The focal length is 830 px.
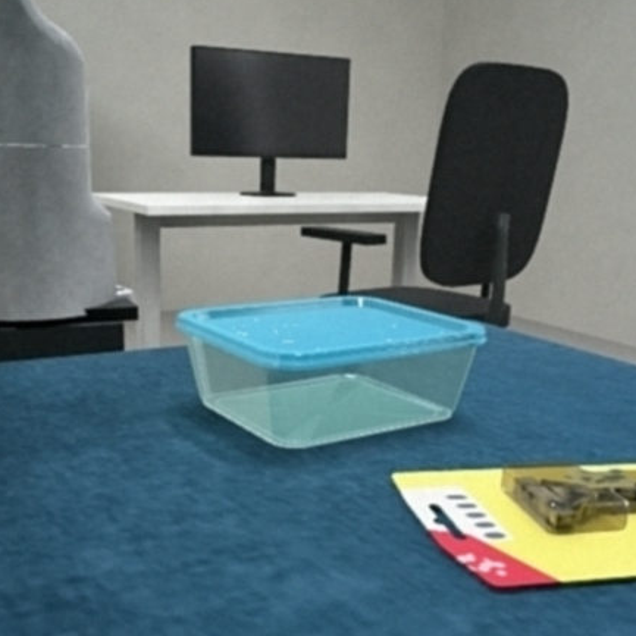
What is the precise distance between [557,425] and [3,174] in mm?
462

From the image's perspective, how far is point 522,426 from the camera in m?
0.462

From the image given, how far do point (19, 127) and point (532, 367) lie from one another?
0.434 meters

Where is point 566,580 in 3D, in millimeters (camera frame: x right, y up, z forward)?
(86, -91, 289)

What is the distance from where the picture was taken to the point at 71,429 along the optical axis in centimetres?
42.8

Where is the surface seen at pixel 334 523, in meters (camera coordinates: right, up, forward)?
(0.006, -0.082, 0.331)

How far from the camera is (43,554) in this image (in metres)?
0.295

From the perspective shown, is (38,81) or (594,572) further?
(38,81)

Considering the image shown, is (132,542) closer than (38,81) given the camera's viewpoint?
Yes

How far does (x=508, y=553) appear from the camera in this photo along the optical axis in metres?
0.307

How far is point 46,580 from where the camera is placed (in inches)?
10.89

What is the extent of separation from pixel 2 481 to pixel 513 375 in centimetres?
34.7

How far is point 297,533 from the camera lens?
32.0cm

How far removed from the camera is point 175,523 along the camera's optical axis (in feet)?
1.064

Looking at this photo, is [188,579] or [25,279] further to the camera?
[25,279]

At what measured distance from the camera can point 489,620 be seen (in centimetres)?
26.6

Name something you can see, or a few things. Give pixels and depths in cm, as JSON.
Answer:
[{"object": "yellow razor package", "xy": [555, 516], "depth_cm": 32.1}, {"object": "clear plastic box", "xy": [388, 395], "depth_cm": 43.0}]
